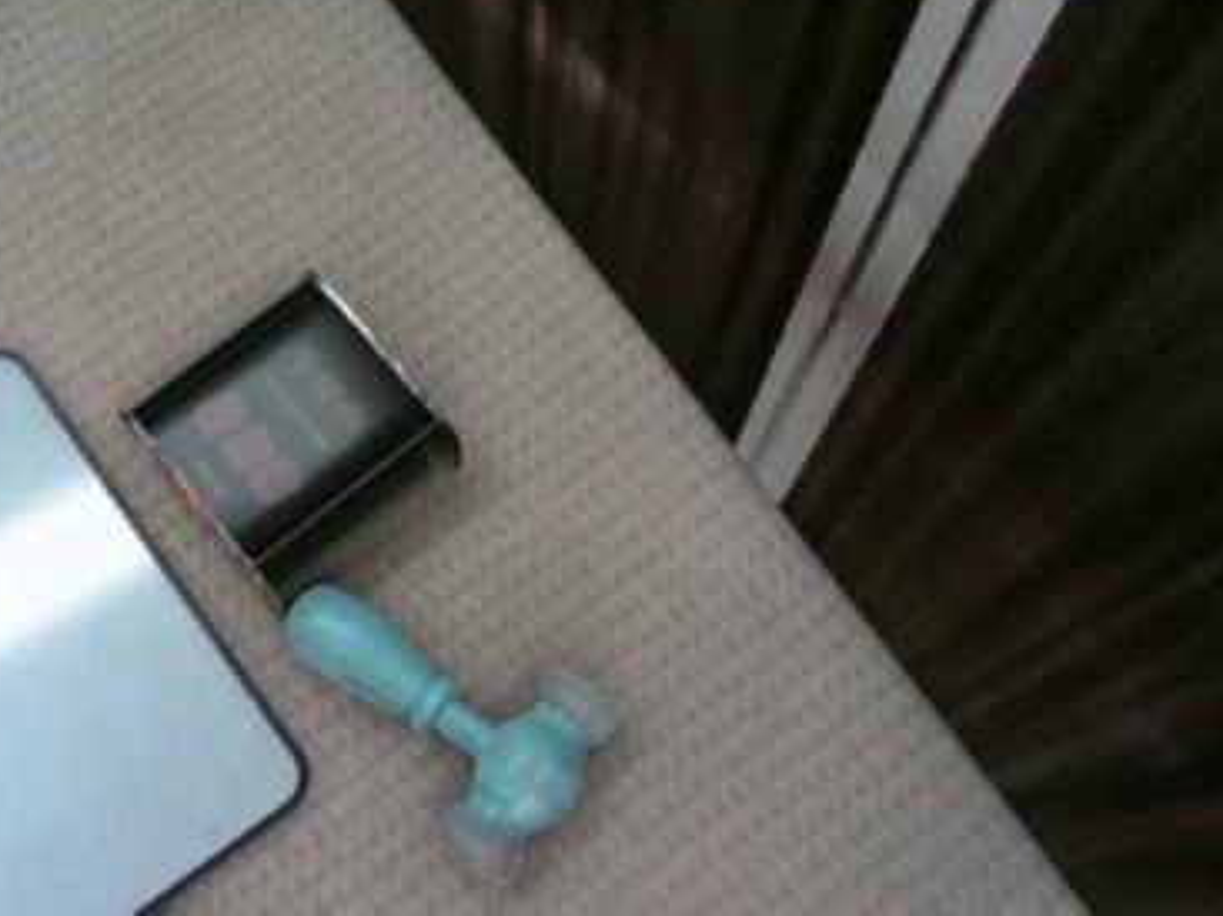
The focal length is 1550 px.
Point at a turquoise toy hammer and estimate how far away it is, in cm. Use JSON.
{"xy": [385, 673], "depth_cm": 56.0}
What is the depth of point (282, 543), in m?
0.559
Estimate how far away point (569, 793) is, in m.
0.543
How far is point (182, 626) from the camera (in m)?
0.593
